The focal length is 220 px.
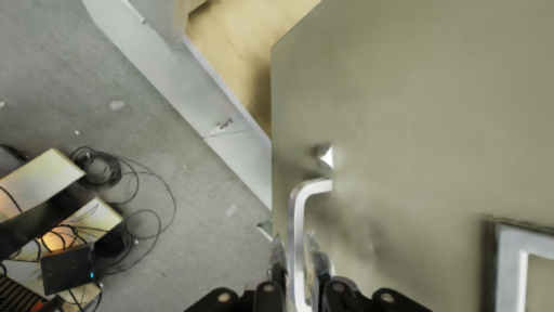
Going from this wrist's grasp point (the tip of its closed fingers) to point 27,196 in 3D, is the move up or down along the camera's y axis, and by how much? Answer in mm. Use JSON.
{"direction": "down", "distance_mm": 86}

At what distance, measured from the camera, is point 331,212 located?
0.155m

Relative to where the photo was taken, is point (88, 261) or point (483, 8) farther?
point (88, 261)

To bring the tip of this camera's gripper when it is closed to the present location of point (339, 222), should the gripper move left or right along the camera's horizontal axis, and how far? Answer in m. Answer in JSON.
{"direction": "right", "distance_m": 0.030}

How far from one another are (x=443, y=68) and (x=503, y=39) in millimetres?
19

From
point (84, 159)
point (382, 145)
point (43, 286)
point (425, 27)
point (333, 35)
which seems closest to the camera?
point (425, 27)

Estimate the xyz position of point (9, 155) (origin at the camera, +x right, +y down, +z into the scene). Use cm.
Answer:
(-97.6, -0.2, 79.2)

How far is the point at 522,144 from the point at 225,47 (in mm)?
349

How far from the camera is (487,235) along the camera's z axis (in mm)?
80

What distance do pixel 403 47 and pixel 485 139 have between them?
5.6 centimetres

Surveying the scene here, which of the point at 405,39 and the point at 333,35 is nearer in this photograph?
the point at 405,39

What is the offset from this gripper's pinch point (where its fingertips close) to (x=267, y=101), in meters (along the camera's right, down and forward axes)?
(-0.028, -0.155, 0.218)

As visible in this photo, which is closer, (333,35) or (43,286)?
(333,35)

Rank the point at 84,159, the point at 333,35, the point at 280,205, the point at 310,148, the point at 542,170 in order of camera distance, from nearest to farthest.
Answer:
1. the point at 542,170
2. the point at 333,35
3. the point at 310,148
4. the point at 280,205
5. the point at 84,159

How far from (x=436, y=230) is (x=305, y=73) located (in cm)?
13.8

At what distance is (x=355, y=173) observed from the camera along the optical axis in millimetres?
134

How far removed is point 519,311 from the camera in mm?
72

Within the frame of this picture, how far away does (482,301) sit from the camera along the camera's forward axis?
82 mm

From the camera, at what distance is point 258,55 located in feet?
1.183

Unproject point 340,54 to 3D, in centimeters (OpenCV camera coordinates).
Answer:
(4.2, -6.6, 14.3)

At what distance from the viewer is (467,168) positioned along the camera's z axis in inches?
3.33

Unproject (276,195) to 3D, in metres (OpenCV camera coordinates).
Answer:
(-0.001, 0.042, 0.230)

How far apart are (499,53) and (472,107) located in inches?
0.74

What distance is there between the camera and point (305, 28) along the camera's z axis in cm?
17.5

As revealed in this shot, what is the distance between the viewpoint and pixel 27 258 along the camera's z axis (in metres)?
0.786

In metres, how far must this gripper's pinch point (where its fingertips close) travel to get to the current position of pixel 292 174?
0.063

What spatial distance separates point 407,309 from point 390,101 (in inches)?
3.60
